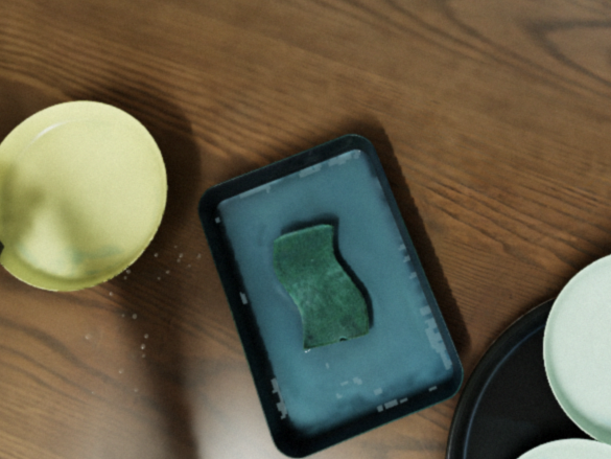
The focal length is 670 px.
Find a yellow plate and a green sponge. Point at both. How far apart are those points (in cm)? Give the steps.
Yellow plate: at (65, 213), depth ~ 66.3 cm
Green sponge: at (314, 285), depth ~ 65.5 cm
Gap in the image plane ~ 25.6 cm
Depth gap = 66.3 - 65.5 = 0.8 cm
Straight-line distance = sqrt(gap in the image plane**2 + depth gap**2) = sqrt(25.6**2 + 0.8**2) = 25.6 cm
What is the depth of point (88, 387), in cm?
66.7
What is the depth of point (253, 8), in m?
0.753
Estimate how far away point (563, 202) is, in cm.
69.0
